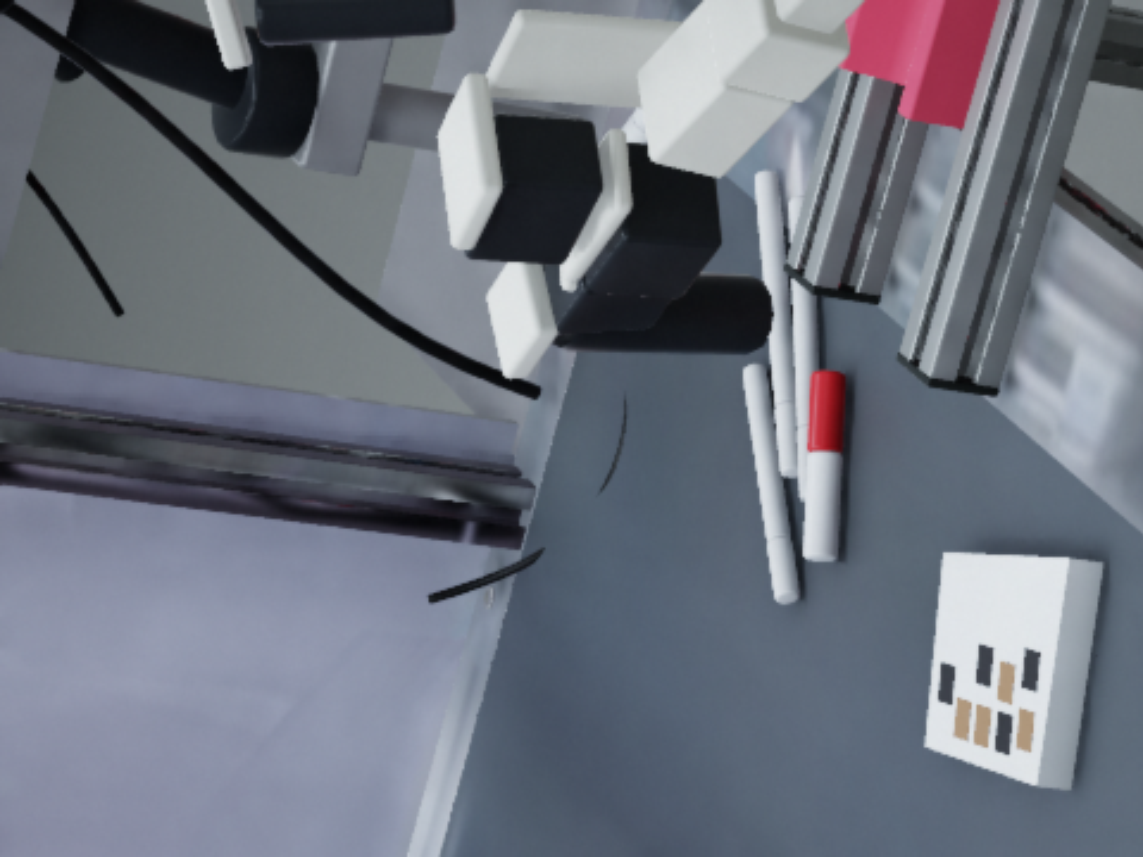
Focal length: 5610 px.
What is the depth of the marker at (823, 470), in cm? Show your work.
Actual span ≈ 7.4 cm
Opposite edges: (820, 561), (828, 371)
Span in pixels = √((828 − 820)² + (561 − 371)²) = 190 px
Depth = focal length × actual span / span in pixels = 5610 × 7.4 / 190 = 218.5 cm
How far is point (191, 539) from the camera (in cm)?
243.2
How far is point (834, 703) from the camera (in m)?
2.15
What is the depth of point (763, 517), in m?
2.23
